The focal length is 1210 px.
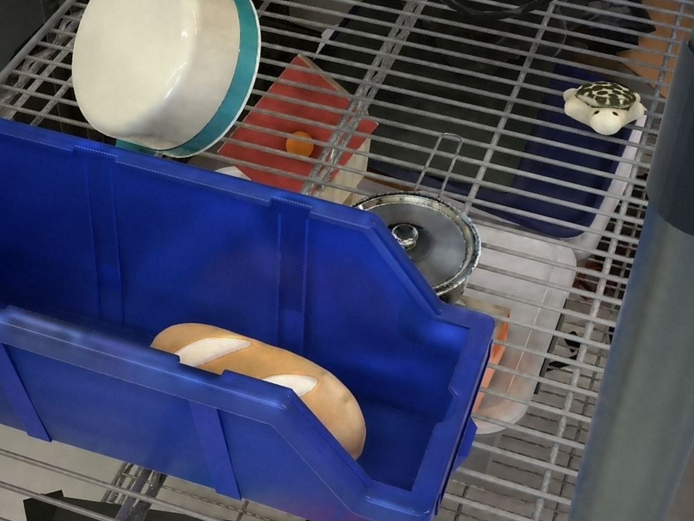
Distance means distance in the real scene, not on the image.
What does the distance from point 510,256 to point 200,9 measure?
2.397 ft

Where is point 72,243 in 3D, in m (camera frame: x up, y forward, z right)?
(0.010, 0.734, -0.166)

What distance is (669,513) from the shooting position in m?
1.504

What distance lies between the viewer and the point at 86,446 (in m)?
0.695

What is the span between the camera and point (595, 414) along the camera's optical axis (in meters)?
0.300

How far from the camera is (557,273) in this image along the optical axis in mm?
1364

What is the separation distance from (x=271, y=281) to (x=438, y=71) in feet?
2.889

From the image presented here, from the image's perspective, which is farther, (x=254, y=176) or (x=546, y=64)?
(x=546, y=64)

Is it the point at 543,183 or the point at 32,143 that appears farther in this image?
the point at 543,183

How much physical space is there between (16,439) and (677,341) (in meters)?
1.426

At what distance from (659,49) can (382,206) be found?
97.2cm

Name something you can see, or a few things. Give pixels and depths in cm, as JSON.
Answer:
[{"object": "white toy", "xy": [597, 101], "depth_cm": 89.1}]

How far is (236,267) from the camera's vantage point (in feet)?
2.299

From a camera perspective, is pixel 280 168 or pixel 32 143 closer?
pixel 32 143

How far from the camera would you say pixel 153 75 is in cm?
74.4

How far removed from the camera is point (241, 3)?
2.531 ft

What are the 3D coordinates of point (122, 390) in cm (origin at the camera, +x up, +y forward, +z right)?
(-6.6, 61.8, -11.4)

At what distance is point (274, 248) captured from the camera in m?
0.681
